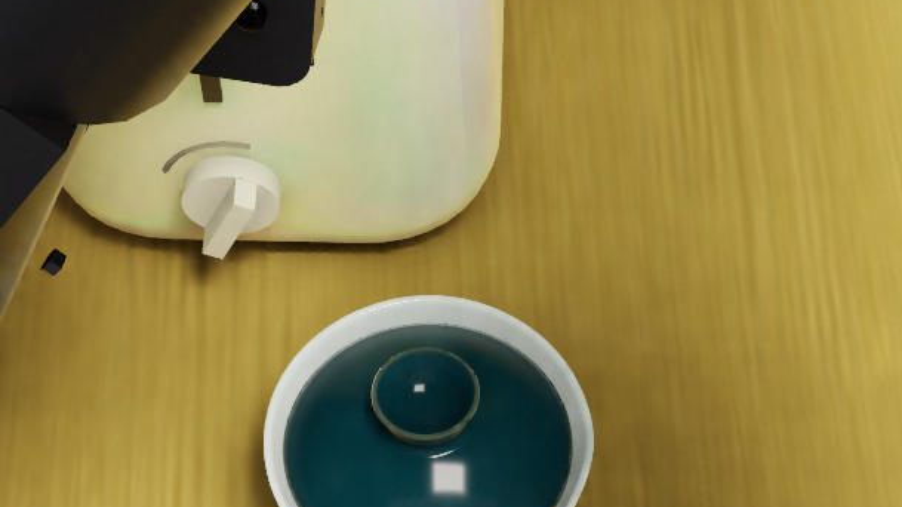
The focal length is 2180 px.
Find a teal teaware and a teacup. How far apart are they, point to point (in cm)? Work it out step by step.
Teal teaware: at (400, 479), depth ~ 53.9 cm
Teacup: at (476, 315), depth ~ 57.9 cm
Difference in the image plane ~ 4.6 cm
Depth difference = 57.9 - 53.9 = 4.0 cm
Total distance = sqrt(difference in the image plane**2 + depth difference**2) = sqrt(4.6**2 + 4.0**2) = 6.1 cm
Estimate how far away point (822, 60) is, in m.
0.688
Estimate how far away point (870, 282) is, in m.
0.645
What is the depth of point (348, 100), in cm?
57.7
